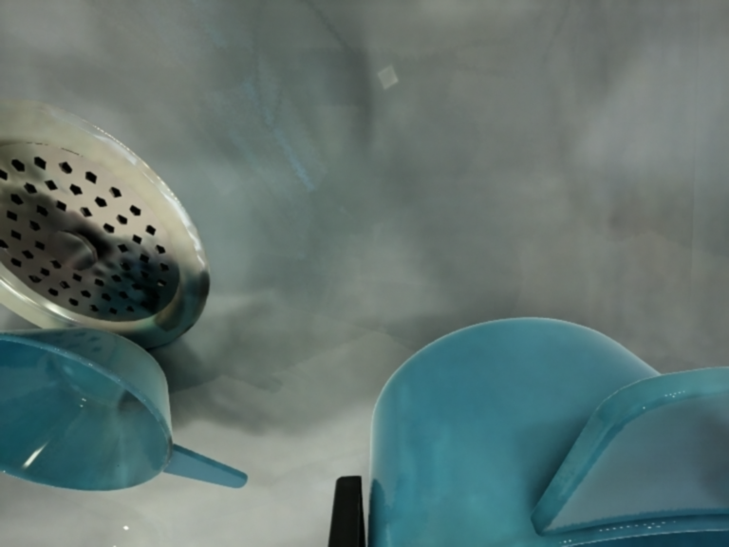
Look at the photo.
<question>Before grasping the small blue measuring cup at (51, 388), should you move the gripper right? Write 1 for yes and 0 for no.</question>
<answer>0</answer>
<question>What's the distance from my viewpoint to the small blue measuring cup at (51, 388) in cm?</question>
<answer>14.3</answer>
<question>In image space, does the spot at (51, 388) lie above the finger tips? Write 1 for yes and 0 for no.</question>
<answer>1</answer>
